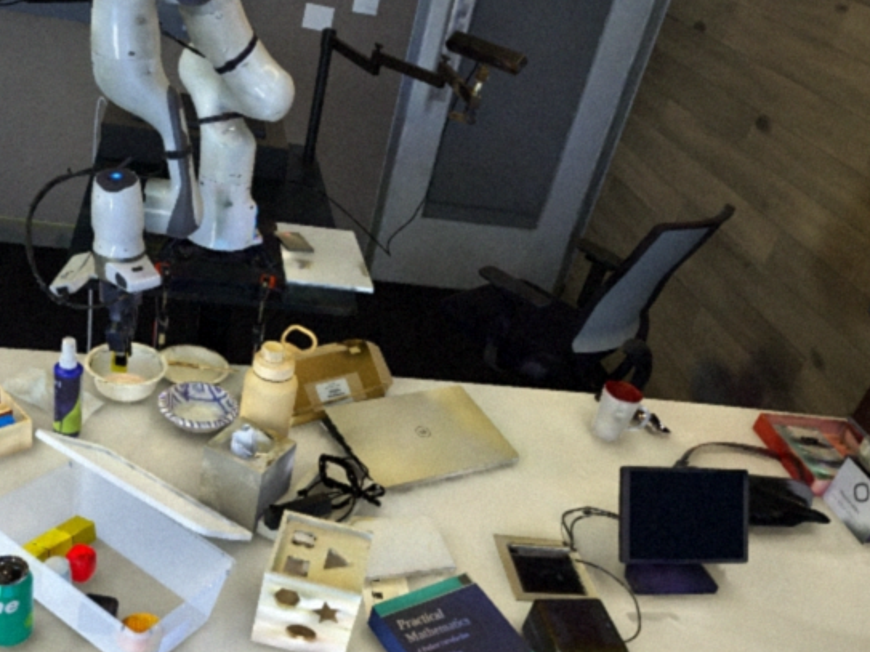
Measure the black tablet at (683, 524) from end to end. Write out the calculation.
Real size ≈ 22.1 cm
Edge pixels: (683, 468), (683, 593)
Apparent size = 593 − 468 = 125 px
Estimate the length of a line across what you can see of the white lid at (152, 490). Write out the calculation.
Real size ≈ 34.8 cm
Edge pixels: (51, 431), (236, 539)
Apparent size = √((236 − 51)² + (539 − 431)²) = 214 px
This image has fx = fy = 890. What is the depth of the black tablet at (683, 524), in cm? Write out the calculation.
Distance from the camera = focal length × real size / apparent size = 890 × 22.1 / 125 = 157.4 cm
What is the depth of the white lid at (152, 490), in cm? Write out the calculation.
Distance from the camera = focal length × real size / apparent size = 890 × 34.8 / 214 = 144.7 cm
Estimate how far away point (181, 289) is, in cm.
180.5
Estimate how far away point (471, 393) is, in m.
1.981
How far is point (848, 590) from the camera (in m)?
1.671
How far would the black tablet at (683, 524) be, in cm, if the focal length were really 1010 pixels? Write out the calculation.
Distance from the camera = focal length × real size / apparent size = 1010 × 22.1 / 125 = 178.6 cm
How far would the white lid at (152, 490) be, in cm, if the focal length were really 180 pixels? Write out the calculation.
Distance from the camera = focal length × real size / apparent size = 180 × 34.8 / 214 = 29.3 cm
